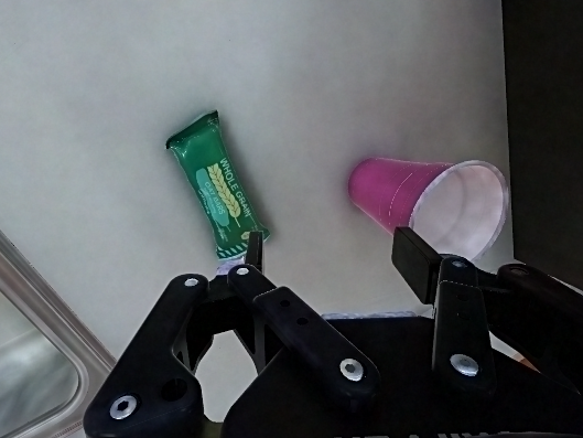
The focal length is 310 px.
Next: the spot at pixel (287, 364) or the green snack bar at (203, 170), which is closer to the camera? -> The spot at pixel (287, 364)
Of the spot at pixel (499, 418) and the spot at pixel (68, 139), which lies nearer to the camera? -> The spot at pixel (499, 418)
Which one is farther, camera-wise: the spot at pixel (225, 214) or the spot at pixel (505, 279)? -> The spot at pixel (225, 214)
